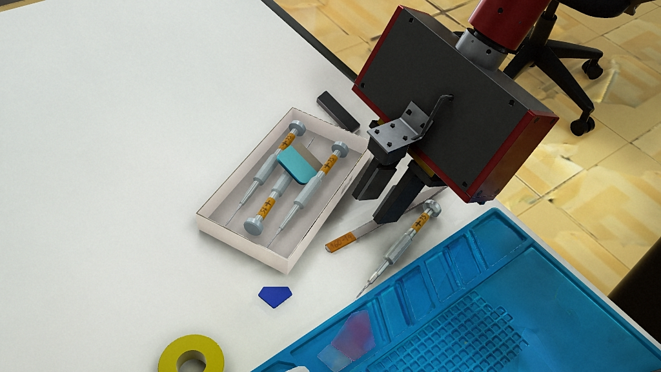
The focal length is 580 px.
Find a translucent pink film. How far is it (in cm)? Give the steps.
Position in the image: (356, 327)
Edges: (344, 323), (374, 346)
Span in the image = sqrt((374 - 344)**2 + (346 - 323)**2) = 38 px
True span ~ 3.1 cm
Distance = focal length * true span / span in the image = 580 * 3.1 / 38 = 47.3 cm
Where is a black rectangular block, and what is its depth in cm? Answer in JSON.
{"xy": [339, 115], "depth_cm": 63.4}
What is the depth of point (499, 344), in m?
0.48
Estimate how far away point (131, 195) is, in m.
0.55
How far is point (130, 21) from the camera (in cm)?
72.2
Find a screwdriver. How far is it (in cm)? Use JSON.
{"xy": [272, 163], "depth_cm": 57.0}
